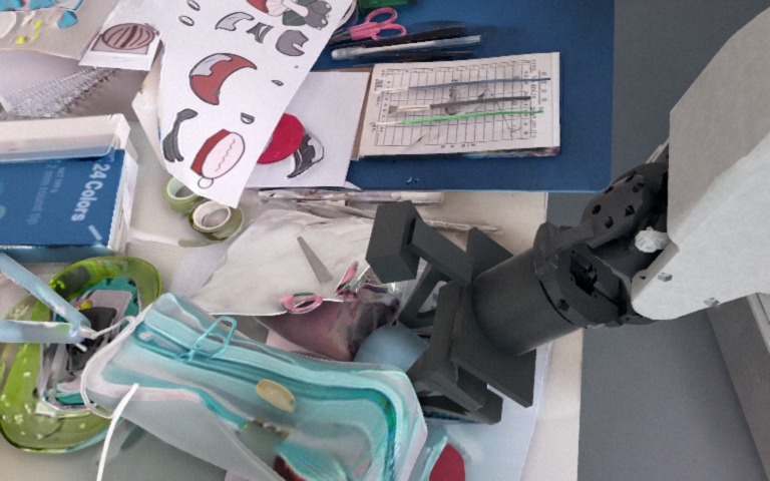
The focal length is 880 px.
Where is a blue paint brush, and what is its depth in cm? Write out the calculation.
Pixel: (379, 90)
Opposite edges: (376, 91), (549, 78)
Span in pixels = sqrt((549 - 376)**2 + (91 - 78)**2) = 173 px
True span ~ 15.9 cm
Distance from the camera = focal length * true span / span in pixels = 880 * 15.9 / 173 = 80.9 cm
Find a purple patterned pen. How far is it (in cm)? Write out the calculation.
Pixel: (413, 195)
Opposite edges: (258, 192), (443, 198)
Span in pixels = sqrt((443 - 258)**2 + (198 - 192)**2) = 185 px
True span ~ 16.2 cm
Distance from the camera = focal length * true span / span in pixels = 880 * 16.2 / 185 = 77.1 cm
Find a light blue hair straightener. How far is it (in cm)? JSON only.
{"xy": [67, 331], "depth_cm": 64.2}
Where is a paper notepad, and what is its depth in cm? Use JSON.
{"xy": [533, 138], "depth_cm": 74.6}
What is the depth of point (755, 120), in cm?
37.0
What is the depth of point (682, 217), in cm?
40.5
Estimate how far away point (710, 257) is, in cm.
41.5
